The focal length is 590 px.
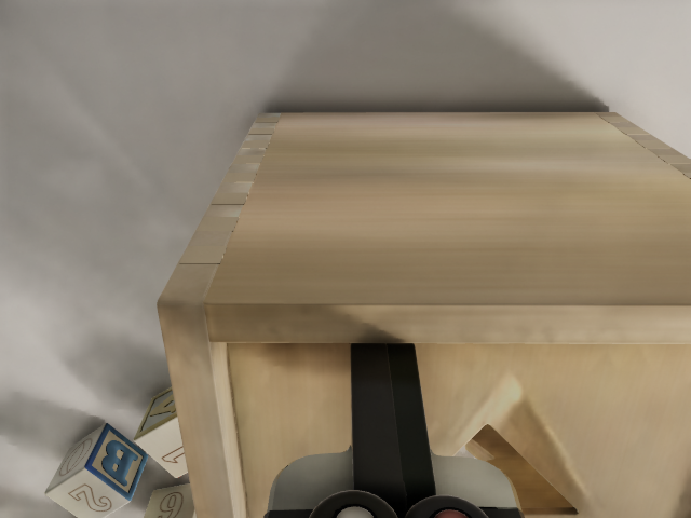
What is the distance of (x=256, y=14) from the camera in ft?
0.708

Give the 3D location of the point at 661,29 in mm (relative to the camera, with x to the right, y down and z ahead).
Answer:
(116, -85, 218)

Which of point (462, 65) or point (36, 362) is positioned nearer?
point (462, 65)

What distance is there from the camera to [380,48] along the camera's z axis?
0.221 metres

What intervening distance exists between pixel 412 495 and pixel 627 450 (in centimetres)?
8.0

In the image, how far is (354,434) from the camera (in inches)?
3.56

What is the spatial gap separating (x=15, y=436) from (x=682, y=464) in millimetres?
312

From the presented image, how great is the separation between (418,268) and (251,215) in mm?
46

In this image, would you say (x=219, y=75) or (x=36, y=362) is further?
(x=36, y=362)

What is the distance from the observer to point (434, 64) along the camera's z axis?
224 mm

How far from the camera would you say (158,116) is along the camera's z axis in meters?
0.233

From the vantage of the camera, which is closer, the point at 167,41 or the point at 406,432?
the point at 406,432

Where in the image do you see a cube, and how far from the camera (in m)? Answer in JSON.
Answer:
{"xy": [99, 468], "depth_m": 0.288}

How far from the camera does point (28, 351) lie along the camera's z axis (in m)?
0.287

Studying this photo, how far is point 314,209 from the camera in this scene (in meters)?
0.145

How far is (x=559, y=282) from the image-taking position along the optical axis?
4.48 inches

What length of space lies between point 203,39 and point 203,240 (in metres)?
0.120

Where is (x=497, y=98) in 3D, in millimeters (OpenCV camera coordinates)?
(59, -62, 230)
